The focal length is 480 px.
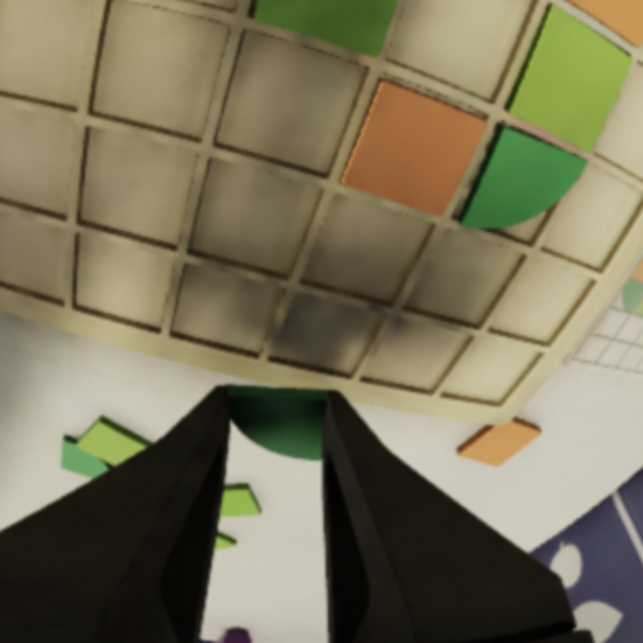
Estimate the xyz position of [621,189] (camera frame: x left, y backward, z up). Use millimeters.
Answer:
(-83, -111, 33)

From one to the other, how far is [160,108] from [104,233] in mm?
35

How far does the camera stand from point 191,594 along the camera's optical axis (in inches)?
3.35

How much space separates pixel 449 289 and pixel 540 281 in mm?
28

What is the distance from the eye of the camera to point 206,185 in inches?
4.12

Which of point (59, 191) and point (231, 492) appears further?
point (231, 492)

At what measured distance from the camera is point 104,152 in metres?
0.097

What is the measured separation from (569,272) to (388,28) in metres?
0.087

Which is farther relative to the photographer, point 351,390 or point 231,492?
point 231,492

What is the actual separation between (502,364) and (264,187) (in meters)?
0.096

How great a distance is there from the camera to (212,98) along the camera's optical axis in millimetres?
89

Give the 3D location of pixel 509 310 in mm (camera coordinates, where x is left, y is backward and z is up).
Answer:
(-56, -135, 2)

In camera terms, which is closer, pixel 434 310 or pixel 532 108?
pixel 532 108

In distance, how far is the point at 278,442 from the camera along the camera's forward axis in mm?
121

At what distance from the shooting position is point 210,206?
0.355 feet

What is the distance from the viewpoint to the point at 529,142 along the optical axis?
0.319ft

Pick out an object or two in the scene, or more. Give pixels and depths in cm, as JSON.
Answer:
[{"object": "green quarter round tile", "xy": [276, 420], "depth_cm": 11.5}, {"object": "wooden grid board", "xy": [21, 88], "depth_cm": 8.4}, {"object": "green square tile", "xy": [594, 75], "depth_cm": 8.7}]

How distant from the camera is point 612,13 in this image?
7.7 centimetres
